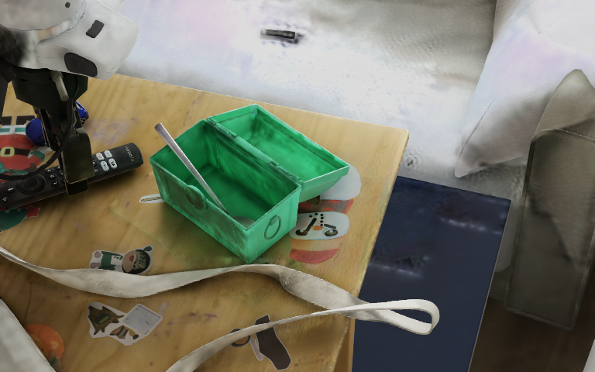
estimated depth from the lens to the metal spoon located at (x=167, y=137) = 1.24 m.
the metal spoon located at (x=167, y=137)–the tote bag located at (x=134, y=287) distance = 0.15 m.
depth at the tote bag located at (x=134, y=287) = 1.20 m.
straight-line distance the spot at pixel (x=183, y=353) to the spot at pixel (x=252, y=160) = 0.21 m.
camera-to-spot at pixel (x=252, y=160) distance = 1.25 m.
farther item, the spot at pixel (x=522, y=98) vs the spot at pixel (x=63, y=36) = The spot at pixel (x=522, y=98).
